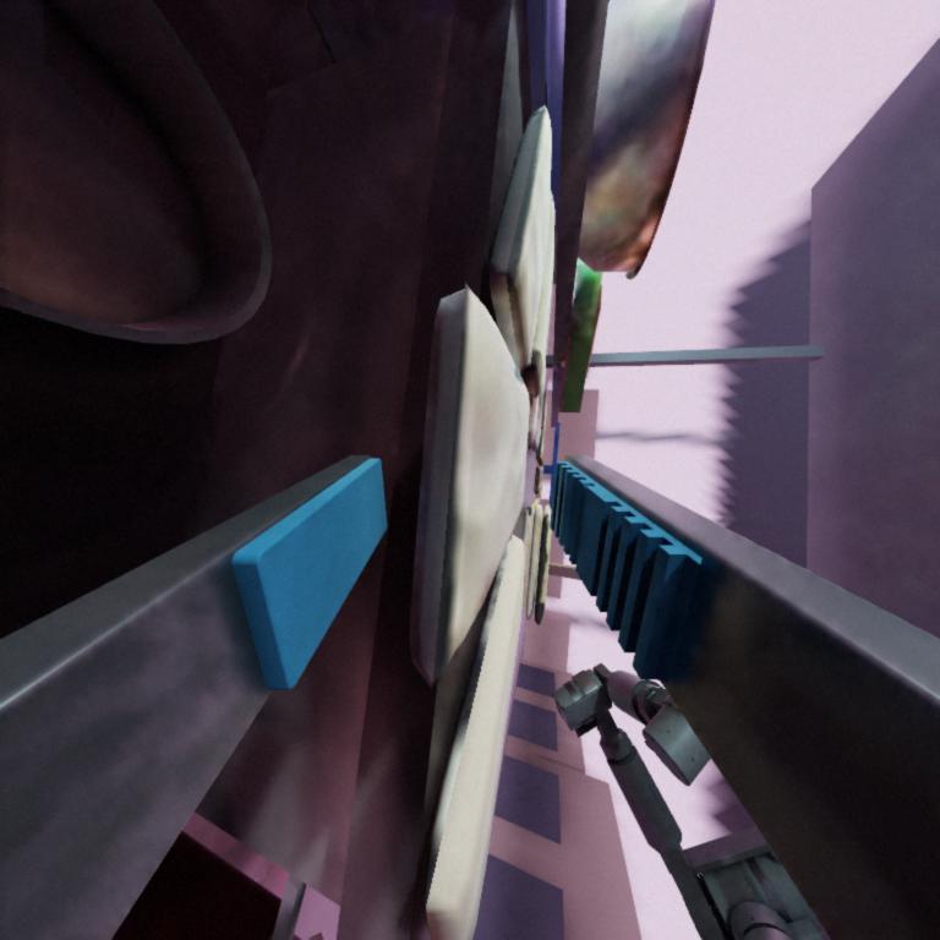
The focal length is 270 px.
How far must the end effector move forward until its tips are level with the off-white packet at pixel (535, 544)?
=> 12.2 inches
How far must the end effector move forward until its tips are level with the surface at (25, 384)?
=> 1.2 inches
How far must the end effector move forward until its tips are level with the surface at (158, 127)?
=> 2.7 inches
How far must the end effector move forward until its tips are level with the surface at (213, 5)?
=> 5.0 inches
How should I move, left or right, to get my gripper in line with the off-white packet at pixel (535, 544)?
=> Right
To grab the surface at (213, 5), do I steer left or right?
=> Left
